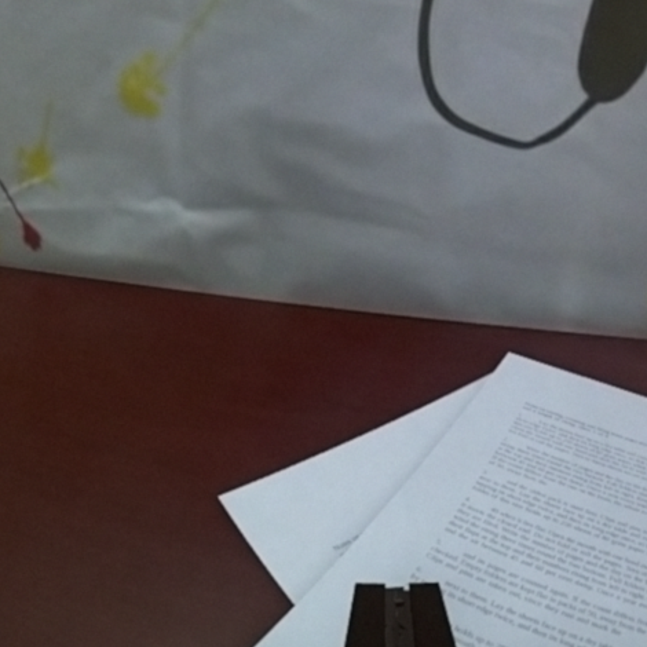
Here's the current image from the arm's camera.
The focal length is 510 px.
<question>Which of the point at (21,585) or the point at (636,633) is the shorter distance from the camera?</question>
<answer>The point at (636,633)</answer>
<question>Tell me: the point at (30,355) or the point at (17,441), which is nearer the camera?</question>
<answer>The point at (17,441)</answer>
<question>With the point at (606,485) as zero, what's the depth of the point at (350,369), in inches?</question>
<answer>3.9 inches</answer>
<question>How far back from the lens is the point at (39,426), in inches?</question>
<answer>9.6 inches</answer>
